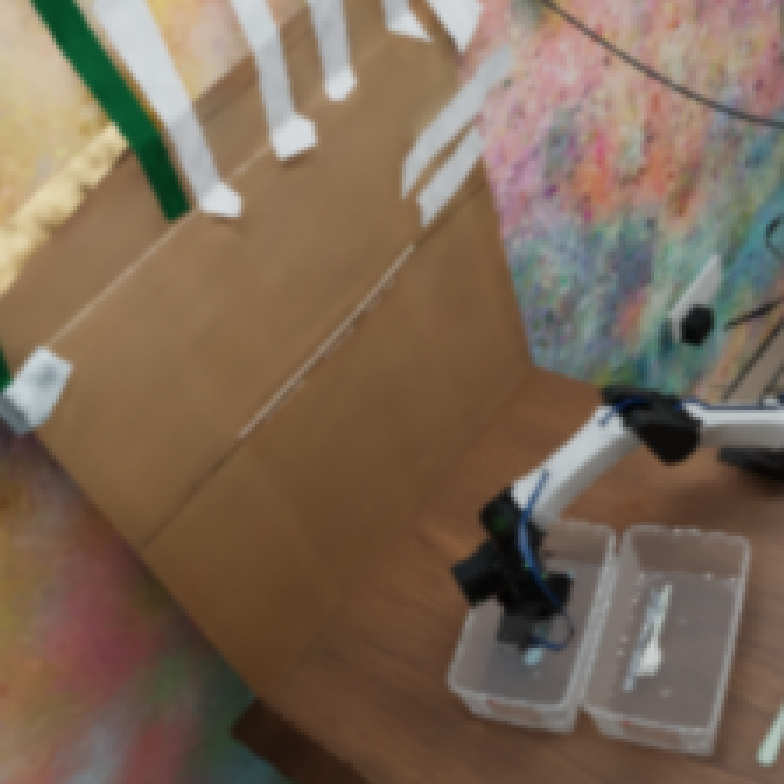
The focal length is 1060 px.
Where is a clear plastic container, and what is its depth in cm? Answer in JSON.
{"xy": [645, 561], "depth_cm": 164.8}
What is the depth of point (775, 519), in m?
1.649
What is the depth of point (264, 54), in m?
1.294
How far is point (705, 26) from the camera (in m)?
2.120
